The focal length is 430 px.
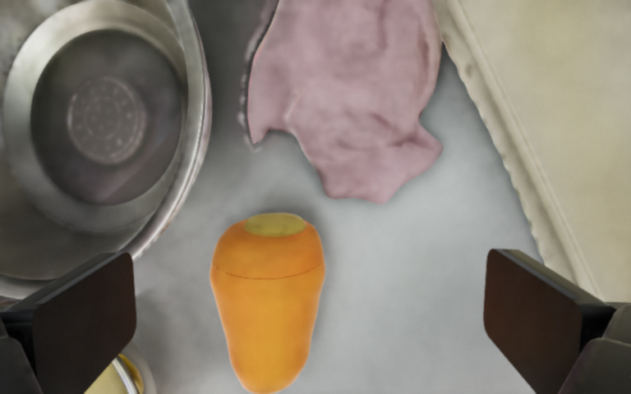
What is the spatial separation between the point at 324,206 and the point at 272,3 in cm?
15.0

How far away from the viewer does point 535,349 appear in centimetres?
8.2

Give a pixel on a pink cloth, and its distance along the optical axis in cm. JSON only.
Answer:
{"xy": [381, 55], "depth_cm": 26.6}

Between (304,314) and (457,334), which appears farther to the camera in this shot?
(457,334)

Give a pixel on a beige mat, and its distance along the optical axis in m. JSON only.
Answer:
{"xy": [534, 213], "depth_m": 0.275}

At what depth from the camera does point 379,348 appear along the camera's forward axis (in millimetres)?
309

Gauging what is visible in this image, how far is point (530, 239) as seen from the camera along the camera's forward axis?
0.921ft

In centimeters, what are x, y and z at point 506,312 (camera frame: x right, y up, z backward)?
(4.2, -2.5, -9.5)

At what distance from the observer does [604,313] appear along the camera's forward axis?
2.68 inches

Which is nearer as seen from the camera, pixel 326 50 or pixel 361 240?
pixel 326 50

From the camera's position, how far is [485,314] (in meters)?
0.107

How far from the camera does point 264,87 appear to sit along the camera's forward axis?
30.8 cm

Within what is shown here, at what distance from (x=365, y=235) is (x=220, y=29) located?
7.30 inches

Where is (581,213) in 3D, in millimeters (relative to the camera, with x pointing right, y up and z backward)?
(148, -9, -240)

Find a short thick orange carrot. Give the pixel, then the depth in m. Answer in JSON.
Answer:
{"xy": [283, 336], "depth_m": 0.262}

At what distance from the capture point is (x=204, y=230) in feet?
1.093

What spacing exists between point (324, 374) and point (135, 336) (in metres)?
0.159

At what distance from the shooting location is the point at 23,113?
13.12 inches

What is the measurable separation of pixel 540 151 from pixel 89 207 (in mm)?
310

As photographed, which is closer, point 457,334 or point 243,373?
point 243,373
